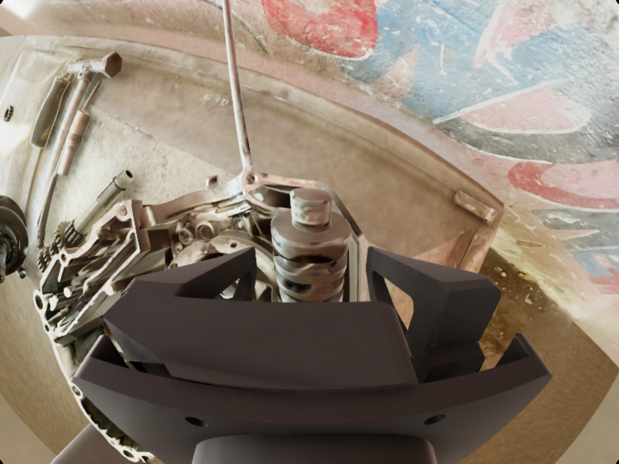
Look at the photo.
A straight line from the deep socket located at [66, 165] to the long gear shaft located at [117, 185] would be 11cm long.
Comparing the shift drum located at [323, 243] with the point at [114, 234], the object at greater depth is the point at [114, 234].
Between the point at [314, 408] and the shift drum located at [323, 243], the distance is 8cm.
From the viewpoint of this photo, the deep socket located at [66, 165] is 23cm away.
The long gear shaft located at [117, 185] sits 22cm from the camera.
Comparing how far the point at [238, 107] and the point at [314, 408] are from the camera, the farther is the point at [238, 107].
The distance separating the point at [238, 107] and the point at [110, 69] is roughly 22cm.
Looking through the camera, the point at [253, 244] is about 19cm away.
